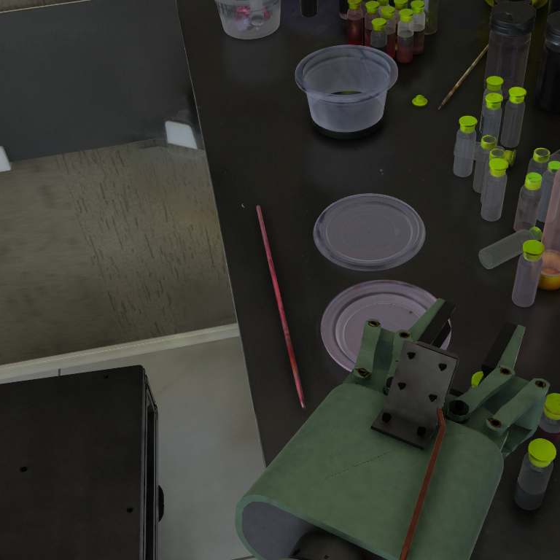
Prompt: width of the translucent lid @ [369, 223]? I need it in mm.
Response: approx. 100 millimeters

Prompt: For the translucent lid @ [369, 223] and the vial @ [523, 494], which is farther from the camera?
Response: the translucent lid

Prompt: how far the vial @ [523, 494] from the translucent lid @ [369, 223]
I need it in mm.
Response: approx. 297 millimeters

